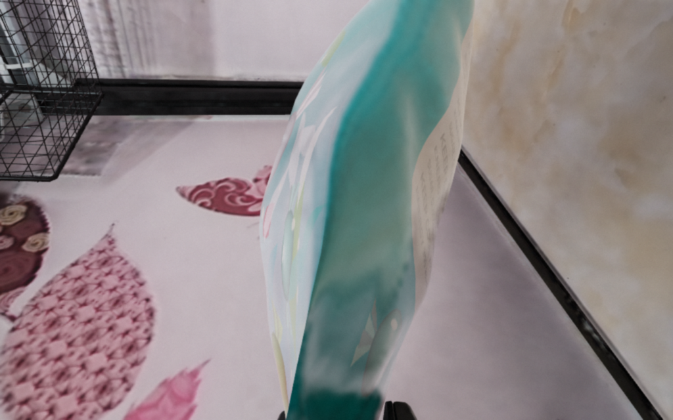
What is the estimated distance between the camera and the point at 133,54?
437 mm

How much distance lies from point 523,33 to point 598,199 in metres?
0.13

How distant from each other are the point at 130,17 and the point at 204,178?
0.622 feet

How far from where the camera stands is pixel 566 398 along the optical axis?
283 millimetres

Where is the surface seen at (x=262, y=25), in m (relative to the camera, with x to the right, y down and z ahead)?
(-0.084, -0.209, 0.448)

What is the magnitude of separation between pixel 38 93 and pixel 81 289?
0.23 meters

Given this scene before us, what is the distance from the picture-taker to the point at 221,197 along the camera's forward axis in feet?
1.25

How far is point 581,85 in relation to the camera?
23.9 cm

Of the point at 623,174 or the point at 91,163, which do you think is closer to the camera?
the point at 623,174

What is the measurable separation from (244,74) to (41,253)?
0.29 meters

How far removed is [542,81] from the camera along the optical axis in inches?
10.54

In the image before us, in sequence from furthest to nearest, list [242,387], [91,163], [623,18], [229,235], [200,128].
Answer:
1. [200,128]
2. [91,163]
3. [229,235]
4. [242,387]
5. [623,18]

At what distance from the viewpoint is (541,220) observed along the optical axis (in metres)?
0.28

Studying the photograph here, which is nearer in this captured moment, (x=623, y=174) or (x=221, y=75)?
(x=623, y=174)

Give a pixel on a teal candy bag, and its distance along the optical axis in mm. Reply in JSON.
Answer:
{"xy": [371, 192], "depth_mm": 43}

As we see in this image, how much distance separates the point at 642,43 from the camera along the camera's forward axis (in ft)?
0.66

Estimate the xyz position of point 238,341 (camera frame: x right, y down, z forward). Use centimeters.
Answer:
(-6.9, 9.4, 28.2)

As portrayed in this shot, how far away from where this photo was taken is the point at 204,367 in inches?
10.43
